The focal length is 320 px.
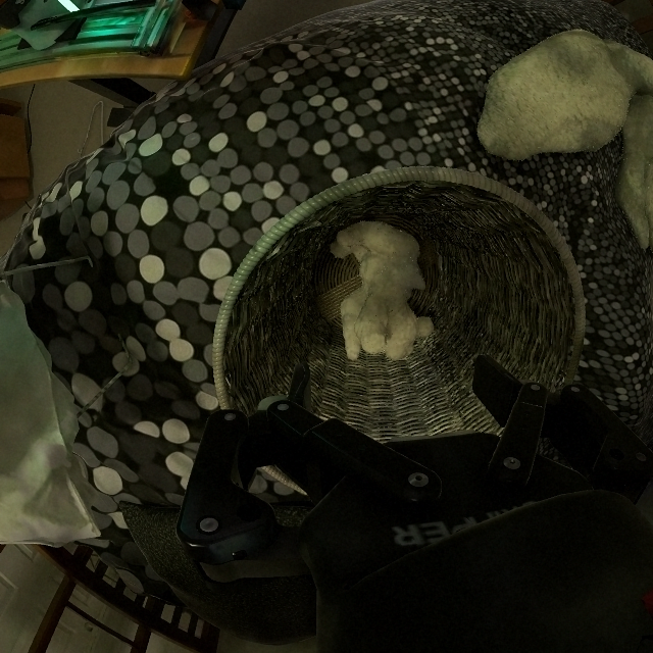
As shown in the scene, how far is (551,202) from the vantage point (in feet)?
1.301

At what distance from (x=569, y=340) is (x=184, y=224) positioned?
0.460m

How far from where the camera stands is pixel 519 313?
10.39 inches

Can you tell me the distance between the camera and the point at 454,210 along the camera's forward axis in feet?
0.768

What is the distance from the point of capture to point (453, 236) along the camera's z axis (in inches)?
12.50

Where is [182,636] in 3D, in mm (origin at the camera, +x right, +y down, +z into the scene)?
(-569, 1220, 762)

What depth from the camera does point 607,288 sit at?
38.5cm

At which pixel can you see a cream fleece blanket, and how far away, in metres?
[589,104], 0.272 metres

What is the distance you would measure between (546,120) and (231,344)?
484mm

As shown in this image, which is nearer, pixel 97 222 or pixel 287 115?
pixel 287 115

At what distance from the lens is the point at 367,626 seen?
0.031 m

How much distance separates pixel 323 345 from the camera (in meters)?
0.418

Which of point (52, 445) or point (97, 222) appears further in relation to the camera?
point (97, 222)

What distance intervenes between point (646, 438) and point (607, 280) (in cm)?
42.4

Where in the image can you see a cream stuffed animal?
(378, 253)

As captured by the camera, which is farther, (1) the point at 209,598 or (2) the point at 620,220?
(1) the point at 209,598

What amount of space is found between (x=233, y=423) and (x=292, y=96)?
1.400ft

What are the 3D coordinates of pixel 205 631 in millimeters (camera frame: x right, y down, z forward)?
(-522, 1314, 883)

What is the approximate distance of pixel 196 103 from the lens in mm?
386
